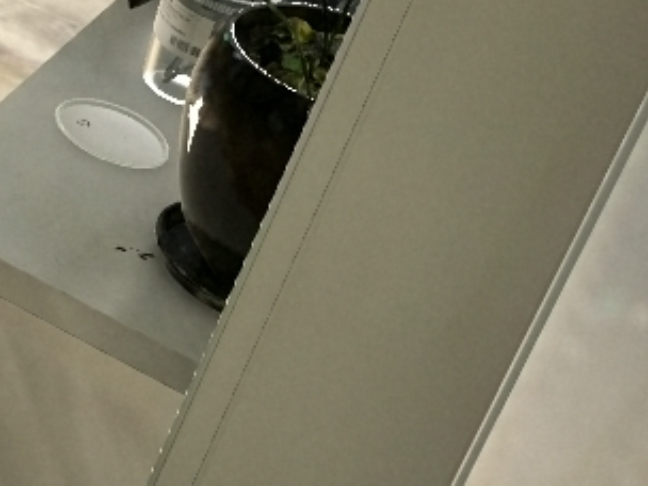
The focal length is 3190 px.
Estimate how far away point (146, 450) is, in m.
2.776
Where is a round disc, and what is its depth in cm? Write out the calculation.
Position in the image: (94, 128)
Edge pixels: (55, 114), (168, 151)
Span in the image = sqrt((168 - 55)^2 + (151 - 114)^2) = 119 px
True span ≈ 11.5 cm
Distance = focal length * true span / span in the image = 3190 * 11.5 / 119 = 308.3 cm
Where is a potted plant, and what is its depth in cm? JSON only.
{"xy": [263, 60], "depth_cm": 279.7}
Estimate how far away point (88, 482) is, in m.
2.810
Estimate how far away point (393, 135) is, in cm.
175.4
